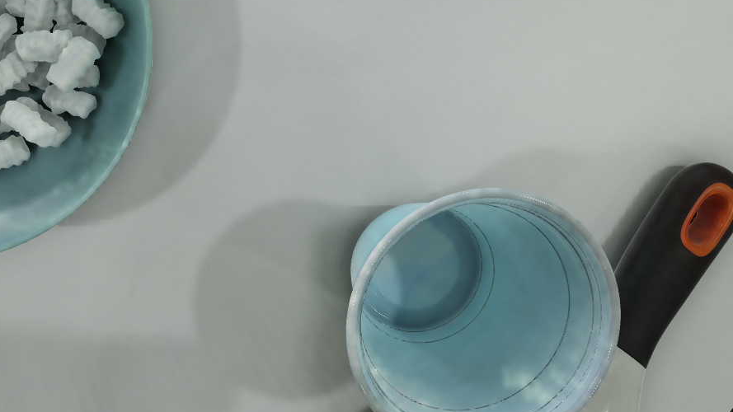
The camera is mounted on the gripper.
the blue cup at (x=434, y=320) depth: 38.1 centimeters
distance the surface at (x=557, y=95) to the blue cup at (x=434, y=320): 12.6 centimeters
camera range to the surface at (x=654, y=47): 38.7 centimeters
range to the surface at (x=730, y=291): 40.5 centimeters
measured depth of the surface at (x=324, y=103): 36.6 centimeters
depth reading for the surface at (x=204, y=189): 36.2 centimeters
